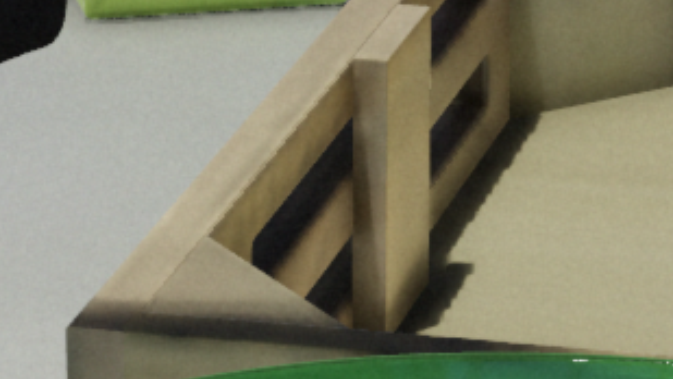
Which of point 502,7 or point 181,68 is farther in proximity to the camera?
point 181,68

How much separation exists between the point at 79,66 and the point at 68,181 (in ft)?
0.225

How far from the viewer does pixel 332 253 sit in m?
0.793

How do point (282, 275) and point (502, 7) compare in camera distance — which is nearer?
point (282, 275)

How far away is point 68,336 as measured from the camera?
0.682 meters

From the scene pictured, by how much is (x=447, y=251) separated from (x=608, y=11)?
9.0 centimetres

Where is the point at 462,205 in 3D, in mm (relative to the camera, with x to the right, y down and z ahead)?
(22, 3, 874)

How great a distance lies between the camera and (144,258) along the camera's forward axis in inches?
27.86

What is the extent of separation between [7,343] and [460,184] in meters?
0.098

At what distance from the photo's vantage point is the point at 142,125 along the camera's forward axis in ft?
3.064

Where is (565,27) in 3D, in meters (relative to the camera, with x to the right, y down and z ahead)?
(0.042, -0.030, 0.921)

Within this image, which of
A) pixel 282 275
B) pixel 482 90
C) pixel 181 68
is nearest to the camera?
pixel 282 275

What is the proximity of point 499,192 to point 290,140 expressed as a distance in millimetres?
126

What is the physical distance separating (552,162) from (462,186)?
0.021 metres

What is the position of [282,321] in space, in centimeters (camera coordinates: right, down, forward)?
(-0.7, 1.8, 68.5)

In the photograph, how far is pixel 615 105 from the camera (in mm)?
927

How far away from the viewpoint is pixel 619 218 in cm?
86.7

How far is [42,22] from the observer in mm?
498

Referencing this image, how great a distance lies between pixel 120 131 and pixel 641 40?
9.7cm

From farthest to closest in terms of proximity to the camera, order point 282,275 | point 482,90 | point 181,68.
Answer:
1. point 181,68
2. point 482,90
3. point 282,275

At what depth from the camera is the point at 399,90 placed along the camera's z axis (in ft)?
2.640

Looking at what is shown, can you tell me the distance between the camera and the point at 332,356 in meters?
0.674
